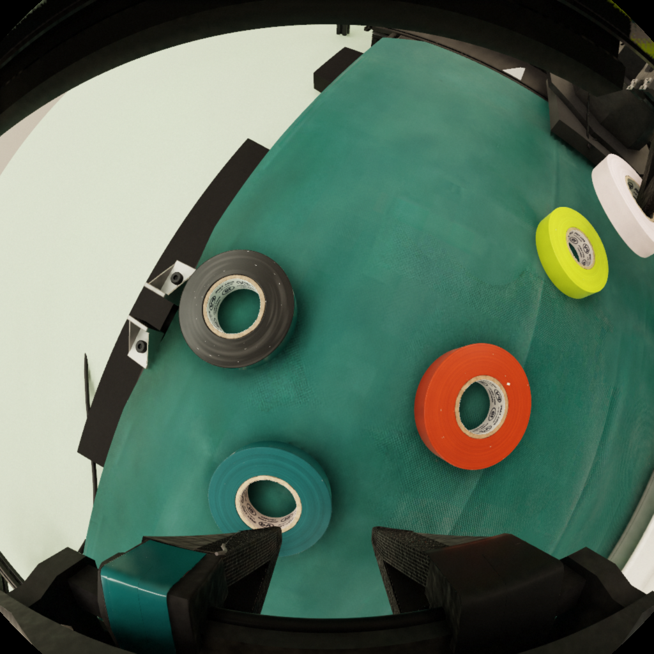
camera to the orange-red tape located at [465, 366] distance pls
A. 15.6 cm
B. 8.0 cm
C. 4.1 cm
A
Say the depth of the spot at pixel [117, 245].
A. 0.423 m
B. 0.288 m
B
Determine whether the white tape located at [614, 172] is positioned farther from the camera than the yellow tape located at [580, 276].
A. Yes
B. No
B
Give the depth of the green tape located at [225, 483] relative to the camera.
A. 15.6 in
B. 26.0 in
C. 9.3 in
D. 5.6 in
D
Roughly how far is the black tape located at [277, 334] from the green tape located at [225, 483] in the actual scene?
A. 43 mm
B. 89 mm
B
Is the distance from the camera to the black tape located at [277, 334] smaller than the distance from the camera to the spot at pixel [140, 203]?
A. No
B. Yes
B
